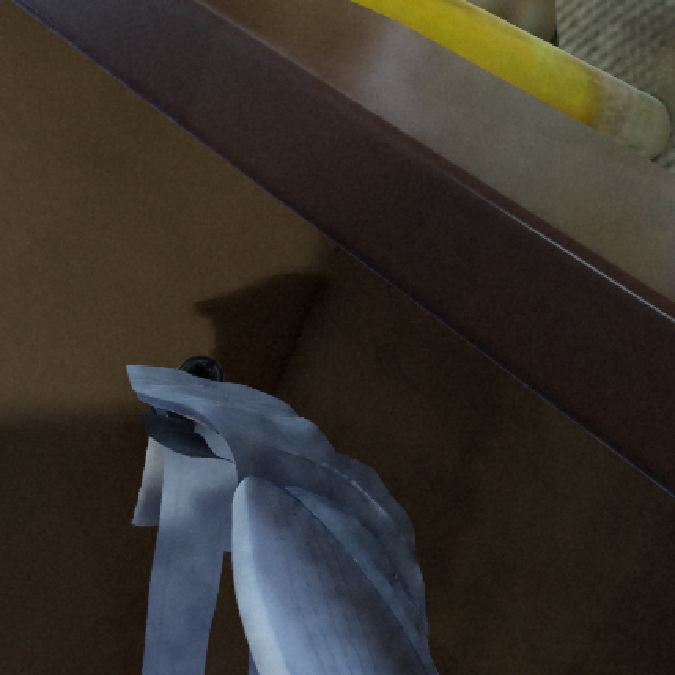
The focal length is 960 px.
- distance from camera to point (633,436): 9 cm.
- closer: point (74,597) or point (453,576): Point (453,576).
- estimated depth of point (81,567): 34 cm.
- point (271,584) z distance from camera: 12 cm.
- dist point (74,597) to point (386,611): 22 cm.
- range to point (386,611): 16 cm.
